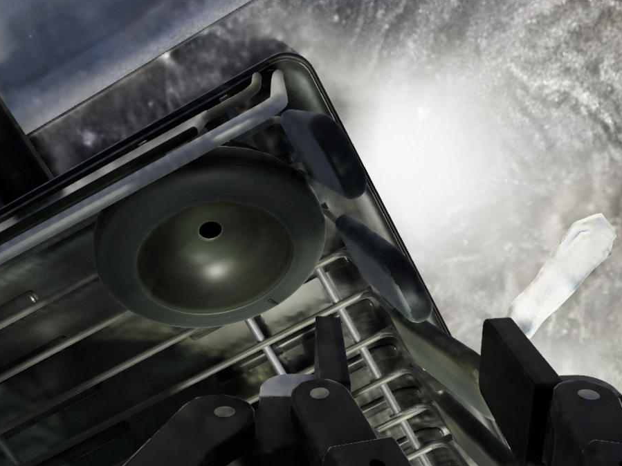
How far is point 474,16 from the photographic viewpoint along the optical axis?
32.8cm

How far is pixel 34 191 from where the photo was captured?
0.30 m

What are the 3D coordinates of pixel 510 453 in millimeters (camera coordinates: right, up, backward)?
(70, -77, -221)

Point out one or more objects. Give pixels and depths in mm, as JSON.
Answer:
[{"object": "white scrap", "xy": [587, 245], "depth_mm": 357}]

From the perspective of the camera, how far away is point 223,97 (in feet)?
0.89

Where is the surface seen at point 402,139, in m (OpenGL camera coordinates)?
(0.049, 0.051, -0.344)

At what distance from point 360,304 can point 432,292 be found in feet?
0.16

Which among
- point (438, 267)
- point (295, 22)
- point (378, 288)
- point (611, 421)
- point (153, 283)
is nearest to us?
point (611, 421)

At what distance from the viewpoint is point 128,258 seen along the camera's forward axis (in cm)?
22.7

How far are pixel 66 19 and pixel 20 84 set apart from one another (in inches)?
2.35

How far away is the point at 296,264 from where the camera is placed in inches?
9.90

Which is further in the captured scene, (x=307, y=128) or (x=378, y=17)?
(x=378, y=17)

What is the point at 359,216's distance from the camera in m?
0.32

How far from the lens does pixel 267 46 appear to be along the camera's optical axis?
32.8 cm

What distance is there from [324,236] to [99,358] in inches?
6.90

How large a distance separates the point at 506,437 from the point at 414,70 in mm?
230

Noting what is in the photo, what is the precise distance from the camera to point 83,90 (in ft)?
1.53

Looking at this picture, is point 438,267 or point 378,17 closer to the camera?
point 378,17
